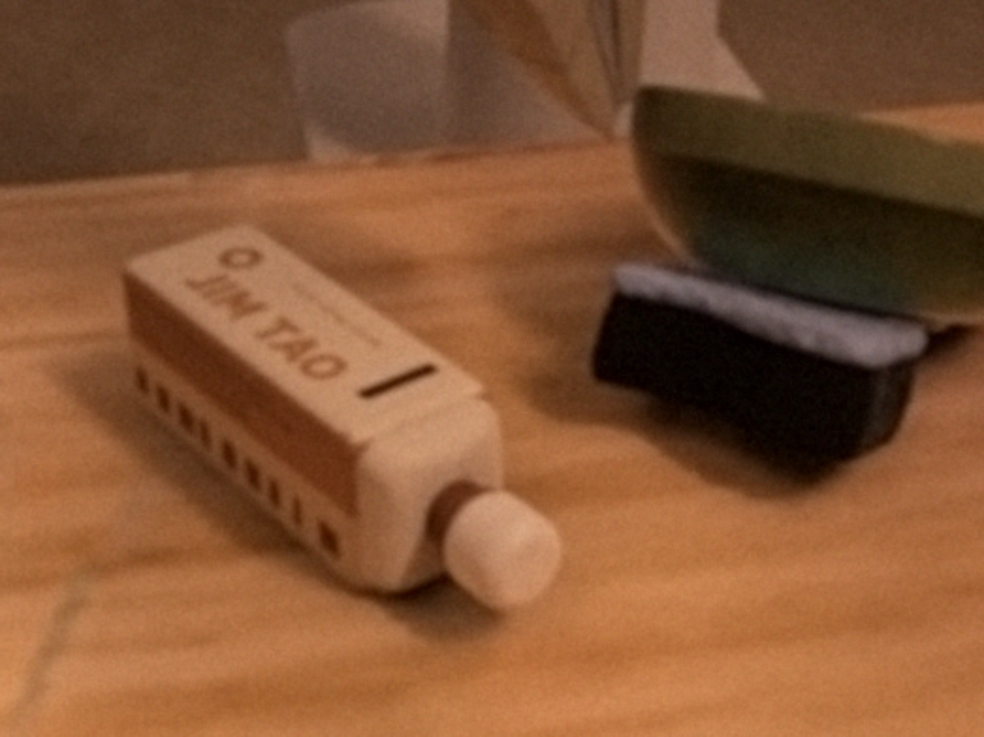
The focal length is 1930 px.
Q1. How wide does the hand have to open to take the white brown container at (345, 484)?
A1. 7.8 centimetres

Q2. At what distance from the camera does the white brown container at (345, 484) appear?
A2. 61.5 centimetres

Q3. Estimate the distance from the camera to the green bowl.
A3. 68.1 centimetres

